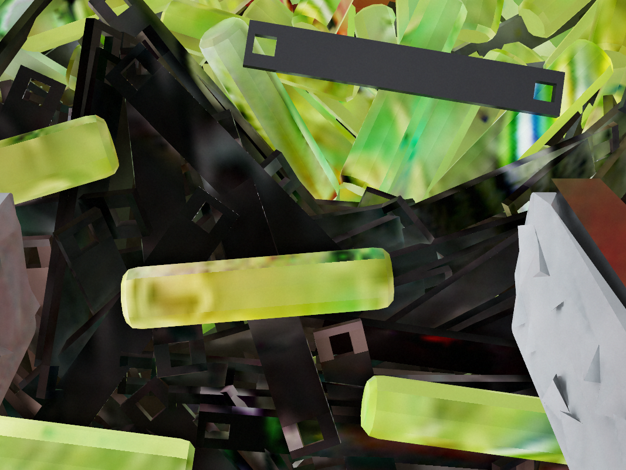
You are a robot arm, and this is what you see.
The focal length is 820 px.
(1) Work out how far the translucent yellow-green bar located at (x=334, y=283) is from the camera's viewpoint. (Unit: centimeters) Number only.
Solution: 11.2
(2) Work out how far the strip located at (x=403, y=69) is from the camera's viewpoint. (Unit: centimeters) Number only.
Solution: 13.4
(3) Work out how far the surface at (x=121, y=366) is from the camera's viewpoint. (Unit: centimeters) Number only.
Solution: 12.2
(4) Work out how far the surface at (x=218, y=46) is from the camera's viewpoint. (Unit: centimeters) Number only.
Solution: 13.2
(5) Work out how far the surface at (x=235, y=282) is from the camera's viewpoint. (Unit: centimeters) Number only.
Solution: 11.2
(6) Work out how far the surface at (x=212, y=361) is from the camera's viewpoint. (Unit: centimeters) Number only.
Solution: 12.4
